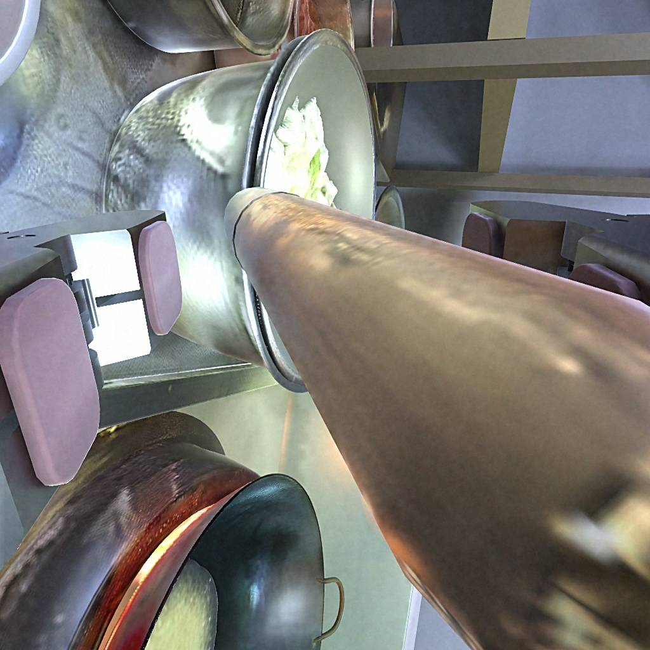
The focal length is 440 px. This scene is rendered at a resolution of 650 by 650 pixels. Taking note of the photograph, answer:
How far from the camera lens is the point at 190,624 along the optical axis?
17.80 inches

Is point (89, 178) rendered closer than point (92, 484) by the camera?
Yes

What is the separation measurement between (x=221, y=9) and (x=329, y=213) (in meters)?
0.290

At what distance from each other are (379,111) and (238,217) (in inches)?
29.64

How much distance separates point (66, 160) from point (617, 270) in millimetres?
355

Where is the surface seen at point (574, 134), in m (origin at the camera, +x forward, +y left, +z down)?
(0.924, -0.523, -0.398)

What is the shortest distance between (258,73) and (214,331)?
0.187m

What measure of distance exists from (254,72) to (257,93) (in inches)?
1.29

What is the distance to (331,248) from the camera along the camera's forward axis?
6.8cm

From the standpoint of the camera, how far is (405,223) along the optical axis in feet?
3.370

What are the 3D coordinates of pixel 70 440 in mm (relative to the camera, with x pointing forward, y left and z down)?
(69, 40, 18)

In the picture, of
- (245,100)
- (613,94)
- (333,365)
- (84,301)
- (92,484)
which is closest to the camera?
(333,365)

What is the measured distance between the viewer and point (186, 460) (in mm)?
455

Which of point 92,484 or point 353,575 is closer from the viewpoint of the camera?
point 92,484

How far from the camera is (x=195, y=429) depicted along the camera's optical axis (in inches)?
21.60

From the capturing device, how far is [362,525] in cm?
81.5

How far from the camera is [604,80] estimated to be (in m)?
0.910

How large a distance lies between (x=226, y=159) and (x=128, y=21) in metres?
0.164

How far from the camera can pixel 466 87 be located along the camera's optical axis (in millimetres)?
993

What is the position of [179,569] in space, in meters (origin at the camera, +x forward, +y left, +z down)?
(0.311, 0.103, 0.172)

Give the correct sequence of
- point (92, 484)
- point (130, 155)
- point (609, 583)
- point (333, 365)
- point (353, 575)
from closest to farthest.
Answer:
point (609, 583) → point (333, 365) → point (130, 155) → point (92, 484) → point (353, 575)

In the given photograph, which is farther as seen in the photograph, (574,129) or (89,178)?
(574,129)

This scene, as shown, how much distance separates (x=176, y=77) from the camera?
408mm
